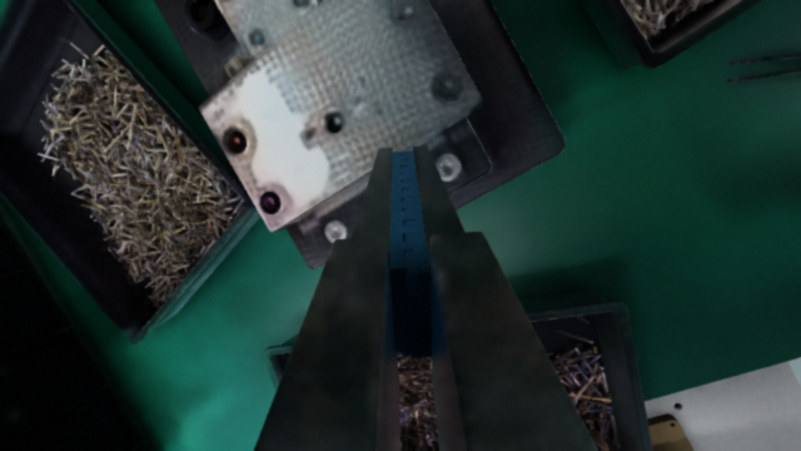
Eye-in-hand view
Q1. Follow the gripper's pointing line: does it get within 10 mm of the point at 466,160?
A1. no

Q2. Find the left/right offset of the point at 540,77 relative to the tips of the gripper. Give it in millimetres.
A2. 89 to the right

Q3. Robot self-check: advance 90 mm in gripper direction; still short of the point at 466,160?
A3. no

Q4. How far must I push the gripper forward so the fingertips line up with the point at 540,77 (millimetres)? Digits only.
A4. 146

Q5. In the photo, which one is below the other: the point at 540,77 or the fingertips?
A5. the fingertips

